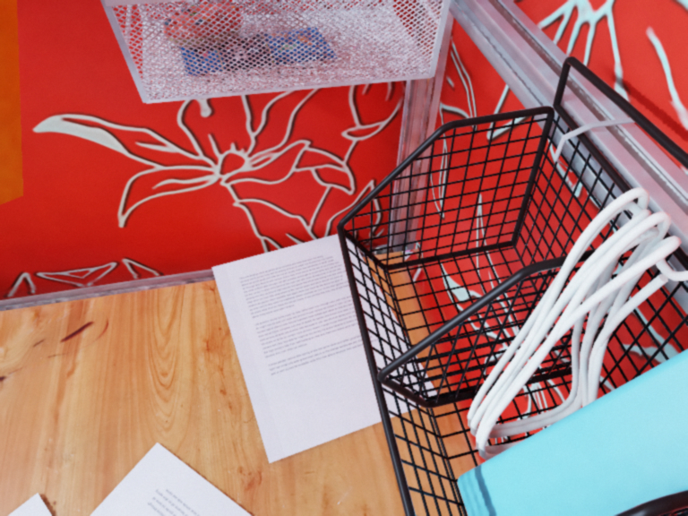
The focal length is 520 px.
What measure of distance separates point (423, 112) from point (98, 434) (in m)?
0.531

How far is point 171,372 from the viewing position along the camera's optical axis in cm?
62.9

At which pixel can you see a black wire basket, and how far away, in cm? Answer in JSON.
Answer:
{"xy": [593, 150], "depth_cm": 29.2}

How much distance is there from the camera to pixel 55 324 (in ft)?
2.199

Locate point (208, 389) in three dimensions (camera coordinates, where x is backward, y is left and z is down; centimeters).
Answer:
(-61.5, 16.2, 15.7)

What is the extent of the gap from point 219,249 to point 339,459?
0.361m

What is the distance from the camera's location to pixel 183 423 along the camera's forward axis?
1.926ft

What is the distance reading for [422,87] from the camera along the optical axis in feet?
1.925

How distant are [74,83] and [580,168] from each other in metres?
0.502

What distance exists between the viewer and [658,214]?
0.659ft

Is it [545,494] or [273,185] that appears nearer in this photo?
[545,494]

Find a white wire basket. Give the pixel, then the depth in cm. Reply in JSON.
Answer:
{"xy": [208, 92], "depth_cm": 41.4}

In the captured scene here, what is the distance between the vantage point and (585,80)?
13.26 inches

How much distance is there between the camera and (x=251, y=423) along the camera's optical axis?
589 mm

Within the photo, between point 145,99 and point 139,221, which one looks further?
point 139,221

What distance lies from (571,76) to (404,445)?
41.4 centimetres

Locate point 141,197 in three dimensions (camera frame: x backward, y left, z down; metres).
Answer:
(-0.671, 0.264, -0.079)

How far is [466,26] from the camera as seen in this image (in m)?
0.441

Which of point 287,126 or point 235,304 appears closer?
point 287,126
